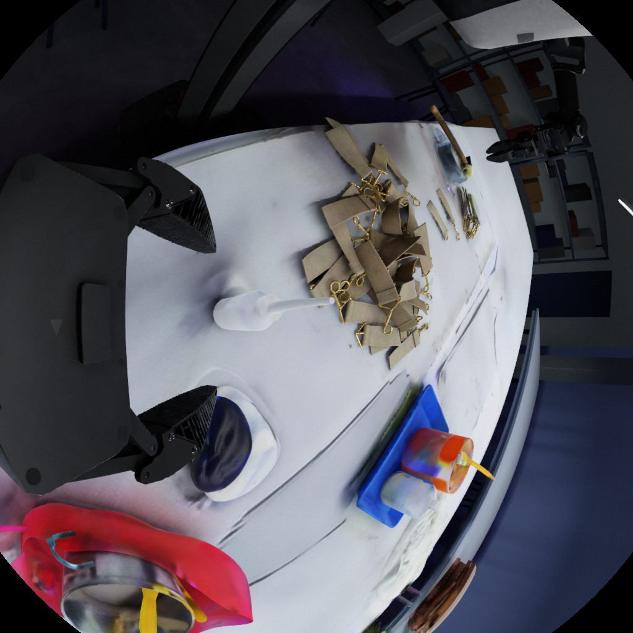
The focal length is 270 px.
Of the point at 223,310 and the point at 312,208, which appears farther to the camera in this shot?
the point at 312,208

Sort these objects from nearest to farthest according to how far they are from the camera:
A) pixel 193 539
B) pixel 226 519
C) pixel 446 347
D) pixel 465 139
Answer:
pixel 193 539 < pixel 226 519 < pixel 446 347 < pixel 465 139

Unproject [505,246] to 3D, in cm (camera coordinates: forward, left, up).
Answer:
(118.3, -101.8, 37.4)

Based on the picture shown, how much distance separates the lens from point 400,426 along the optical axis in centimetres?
50.9

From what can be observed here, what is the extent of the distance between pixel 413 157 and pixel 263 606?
104.7 centimetres

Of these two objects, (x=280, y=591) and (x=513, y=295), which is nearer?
(x=280, y=591)

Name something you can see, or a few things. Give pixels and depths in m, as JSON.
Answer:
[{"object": "tan strap", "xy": [347, 249], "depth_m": 0.392}, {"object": "blue tray", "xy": [434, 419], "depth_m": 0.590}, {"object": "white squeeze bottle", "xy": [237, 313], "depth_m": 0.225}, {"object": "brown strap", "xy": [423, 232], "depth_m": 0.458}]

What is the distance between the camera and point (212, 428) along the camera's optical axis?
25.9 cm

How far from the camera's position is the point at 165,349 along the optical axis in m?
0.255

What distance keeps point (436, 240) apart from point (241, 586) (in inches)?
29.95

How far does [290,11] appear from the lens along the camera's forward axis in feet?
0.797

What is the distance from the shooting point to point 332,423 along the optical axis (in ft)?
1.310

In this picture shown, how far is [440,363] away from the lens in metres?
0.622

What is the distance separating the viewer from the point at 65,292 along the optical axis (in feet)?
0.152

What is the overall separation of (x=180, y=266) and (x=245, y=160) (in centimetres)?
16.6

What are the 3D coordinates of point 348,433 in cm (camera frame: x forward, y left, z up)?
(42.1, -5.4, -19.4)

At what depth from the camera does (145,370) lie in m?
0.240

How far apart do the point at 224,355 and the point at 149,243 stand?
15.1 centimetres
